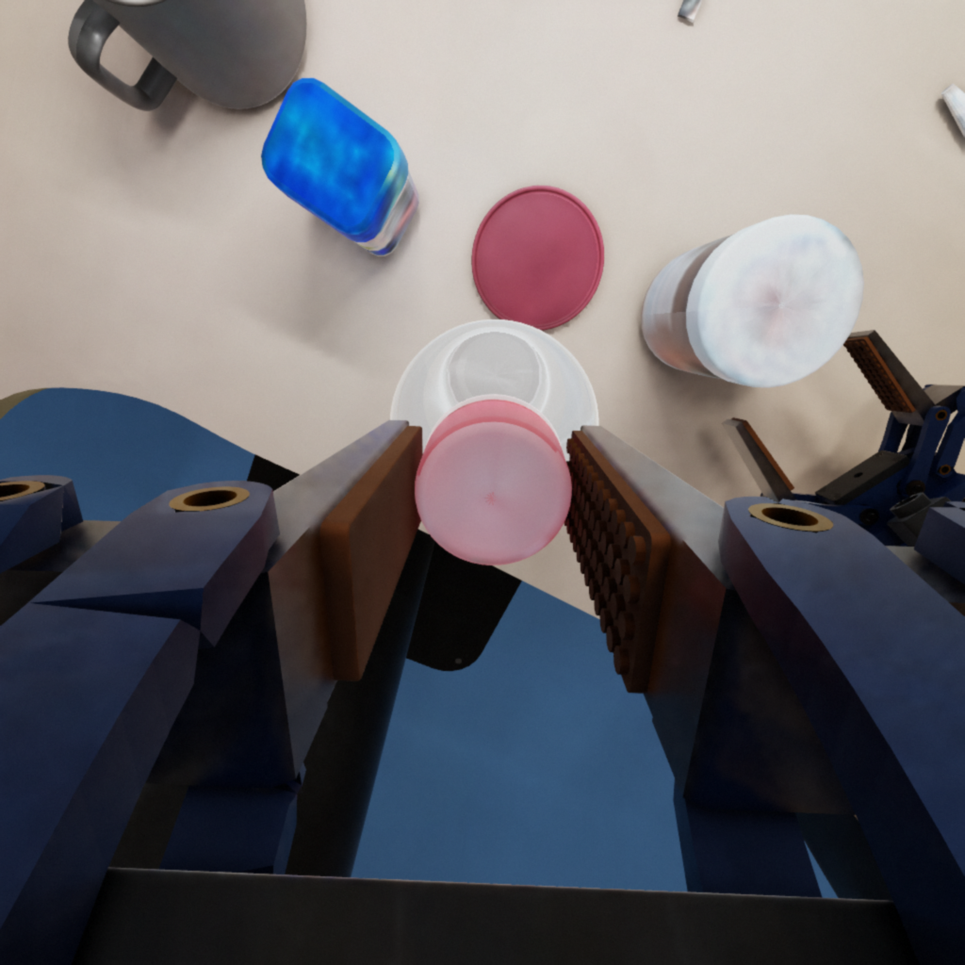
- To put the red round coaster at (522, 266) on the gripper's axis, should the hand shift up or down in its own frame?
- Up
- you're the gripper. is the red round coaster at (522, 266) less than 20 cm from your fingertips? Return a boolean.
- False
